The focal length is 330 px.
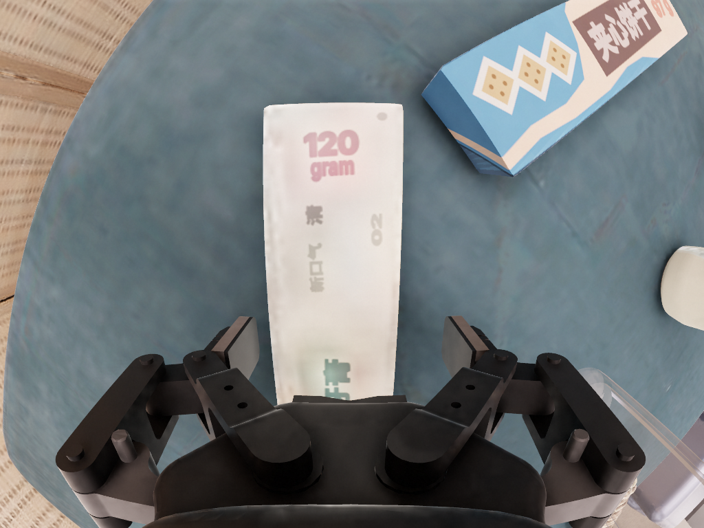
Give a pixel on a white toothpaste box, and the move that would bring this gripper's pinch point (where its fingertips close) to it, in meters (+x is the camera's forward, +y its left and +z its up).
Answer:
(317, 243), offset (-0.015, 0.014, 0.040)

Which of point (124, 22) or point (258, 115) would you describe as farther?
point (124, 22)

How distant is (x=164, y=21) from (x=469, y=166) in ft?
0.68

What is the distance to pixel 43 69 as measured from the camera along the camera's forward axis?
11.44 inches

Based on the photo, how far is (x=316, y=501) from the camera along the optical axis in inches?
1.98

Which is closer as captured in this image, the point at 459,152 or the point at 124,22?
the point at 459,152

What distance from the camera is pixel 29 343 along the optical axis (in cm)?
19.6

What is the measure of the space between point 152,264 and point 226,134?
0.09 m

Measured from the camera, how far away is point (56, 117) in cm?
38.5

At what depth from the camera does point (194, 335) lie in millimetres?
191

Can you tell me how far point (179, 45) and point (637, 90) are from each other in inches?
12.18

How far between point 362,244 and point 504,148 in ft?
0.25

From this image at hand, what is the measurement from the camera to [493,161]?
139 millimetres

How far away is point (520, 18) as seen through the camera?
147mm

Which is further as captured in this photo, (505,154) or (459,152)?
(459,152)

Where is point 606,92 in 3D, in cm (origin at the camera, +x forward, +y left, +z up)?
(11.9, -13.0, 8.8)

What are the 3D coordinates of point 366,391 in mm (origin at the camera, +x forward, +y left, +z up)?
(153, -7, -62)

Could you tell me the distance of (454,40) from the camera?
15.2cm
